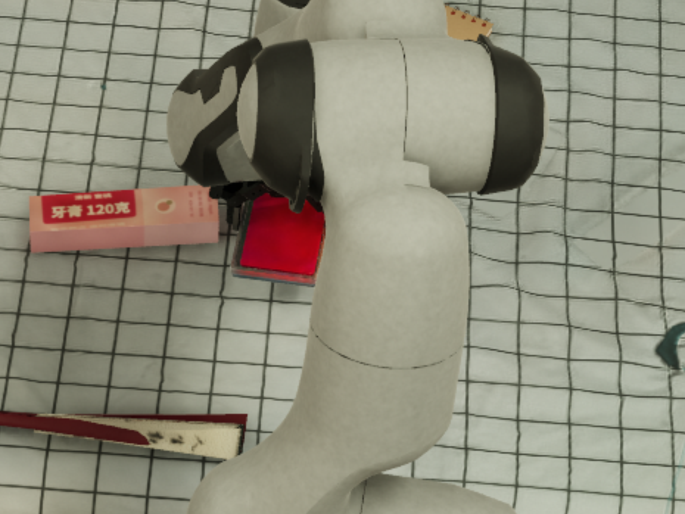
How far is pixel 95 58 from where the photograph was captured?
2714mm

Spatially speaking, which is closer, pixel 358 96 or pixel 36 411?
pixel 358 96

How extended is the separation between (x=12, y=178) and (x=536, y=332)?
54.2 centimetres

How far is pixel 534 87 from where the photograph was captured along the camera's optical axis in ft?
6.02

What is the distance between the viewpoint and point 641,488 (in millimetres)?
2421

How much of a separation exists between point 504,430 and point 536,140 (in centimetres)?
66.8

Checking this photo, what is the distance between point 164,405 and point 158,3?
0.52 meters

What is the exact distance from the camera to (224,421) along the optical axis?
7.931ft

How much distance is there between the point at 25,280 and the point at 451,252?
0.83 meters

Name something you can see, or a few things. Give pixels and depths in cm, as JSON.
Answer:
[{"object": "toothpaste box", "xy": [115, 209], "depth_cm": 254.8}, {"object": "folding fan", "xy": [171, 430], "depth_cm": 239.8}]

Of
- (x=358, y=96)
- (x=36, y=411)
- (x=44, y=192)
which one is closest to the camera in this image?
(x=358, y=96)

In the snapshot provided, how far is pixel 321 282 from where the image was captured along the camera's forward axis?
1.82m

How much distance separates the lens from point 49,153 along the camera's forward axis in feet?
8.63

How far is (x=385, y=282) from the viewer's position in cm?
177.8

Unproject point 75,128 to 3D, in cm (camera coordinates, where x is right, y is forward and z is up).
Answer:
(-26.9, 265.0, 12.9)

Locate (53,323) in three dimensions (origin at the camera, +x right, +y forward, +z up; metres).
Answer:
(-0.275, 2.501, -0.063)

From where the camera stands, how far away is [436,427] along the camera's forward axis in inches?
72.99

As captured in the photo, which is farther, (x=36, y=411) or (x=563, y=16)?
(x=563, y=16)
